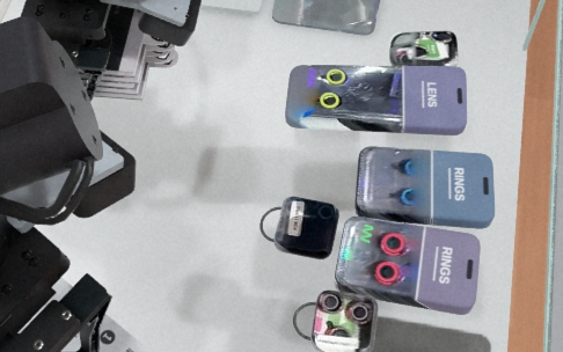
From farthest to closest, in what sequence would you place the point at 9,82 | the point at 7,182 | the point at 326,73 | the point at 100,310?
the point at 326,73 > the point at 100,310 > the point at 7,182 > the point at 9,82

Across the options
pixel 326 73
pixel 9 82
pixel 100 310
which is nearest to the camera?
pixel 9 82

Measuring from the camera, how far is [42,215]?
386 millimetres

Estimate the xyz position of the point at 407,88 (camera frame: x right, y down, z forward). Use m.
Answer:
(0.108, -0.075, 0.730)

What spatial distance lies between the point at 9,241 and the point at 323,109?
338mm

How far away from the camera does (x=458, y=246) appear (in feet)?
2.131

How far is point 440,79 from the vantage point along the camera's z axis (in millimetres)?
735

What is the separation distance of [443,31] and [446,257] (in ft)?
0.741

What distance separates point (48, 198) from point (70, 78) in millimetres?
90

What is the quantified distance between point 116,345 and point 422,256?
0.235m

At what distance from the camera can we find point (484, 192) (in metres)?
0.675

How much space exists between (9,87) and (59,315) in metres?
0.154

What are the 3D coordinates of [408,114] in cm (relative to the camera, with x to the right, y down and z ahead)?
(10.7, -5.2, 71.7)

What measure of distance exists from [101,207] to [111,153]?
3.2 cm

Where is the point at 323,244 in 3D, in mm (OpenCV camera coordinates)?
(33, 53, 658)

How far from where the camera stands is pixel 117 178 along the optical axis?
475mm

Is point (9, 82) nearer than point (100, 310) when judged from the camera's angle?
Yes

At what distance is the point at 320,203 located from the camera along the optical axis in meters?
0.675

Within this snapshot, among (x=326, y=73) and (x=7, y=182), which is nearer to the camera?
(x=7, y=182)

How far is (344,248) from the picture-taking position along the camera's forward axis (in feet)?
2.130

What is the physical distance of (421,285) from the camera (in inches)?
24.93

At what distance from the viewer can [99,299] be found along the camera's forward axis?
45.4cm

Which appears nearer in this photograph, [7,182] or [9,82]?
[9,82]
